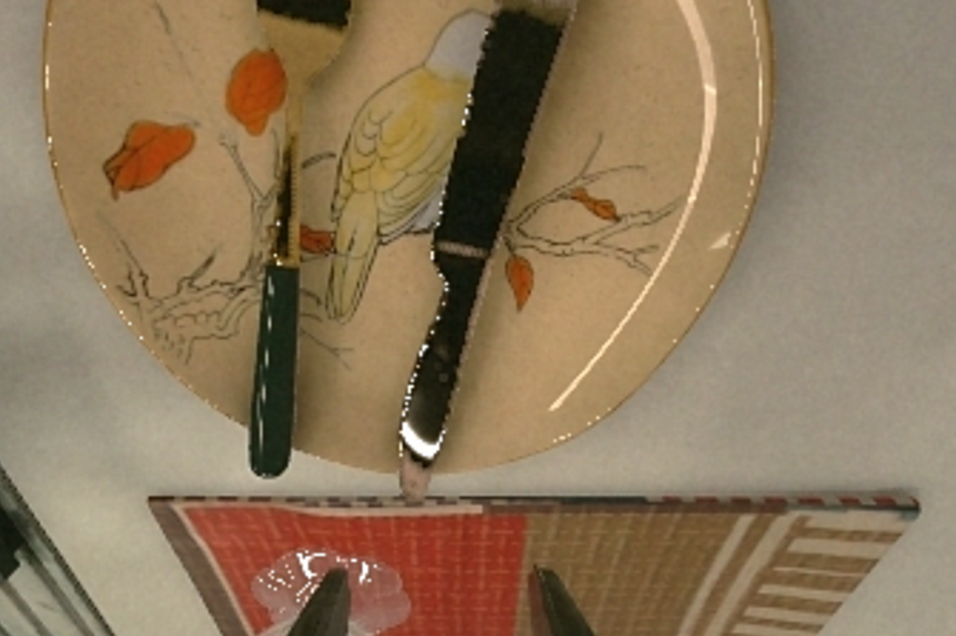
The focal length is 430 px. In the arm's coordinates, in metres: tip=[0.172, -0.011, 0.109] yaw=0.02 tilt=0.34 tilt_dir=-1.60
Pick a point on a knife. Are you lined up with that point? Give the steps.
Knife: pixel (529, 55)
Spot straight below the gripper: (442, 419)
Offset right in the picture ≈ 0.020 m
Offset up in the picture ≈ 0.124 m
Picture right, in the arm's axes = (cos(yaw), sin(yaw)) = (cos(0.02), sin(0.02)) = (1.000, 0.020)
Picture up, in the arm's axes = (-sin(yaw), cos(yaw)) = (-0.020, 1.000)
Move = offset right × picture right + offset up × picture up = 0.020 × (1.000, 0.020) + 0.124 × (-0.020, 1.000) = (0.018, 0.124) m
Target = tip + move = (0.172, -0.011) + (0.018, 0.124) = (0.190, 0.113) m
Distance to move = √(0.018² + 0.124²) = 0.125 m
Lined up (within 0.02 m)? 0.125 ≥ 0.02, so no
